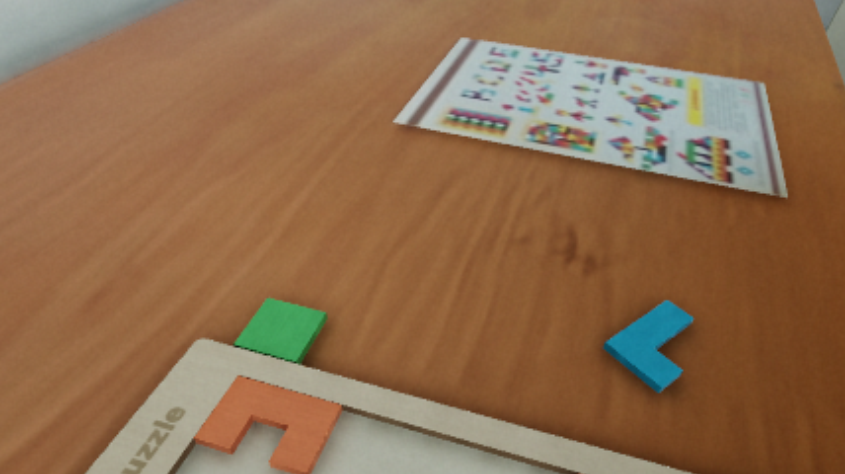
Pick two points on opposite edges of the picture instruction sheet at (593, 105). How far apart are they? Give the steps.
Physical span: about 25.1 cm
Endpoints: (432, 74), (775, 140)
Span in the image = sqrt((775 - 432)^2 + (140 - 74)^2) = 349 px
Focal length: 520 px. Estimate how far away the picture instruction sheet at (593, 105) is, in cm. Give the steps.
Distance from the camera = focal length * physical span / span in the image = 520 * 25.1 / 349 = 37.4 cm
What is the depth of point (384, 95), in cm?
39.5
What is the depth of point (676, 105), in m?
0.388
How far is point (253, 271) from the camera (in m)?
0.262
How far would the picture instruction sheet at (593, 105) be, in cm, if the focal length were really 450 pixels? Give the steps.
Distance from the camera = focal length * physical span / span in the image = 450 * 25.1 / 349 = 32.4 cm
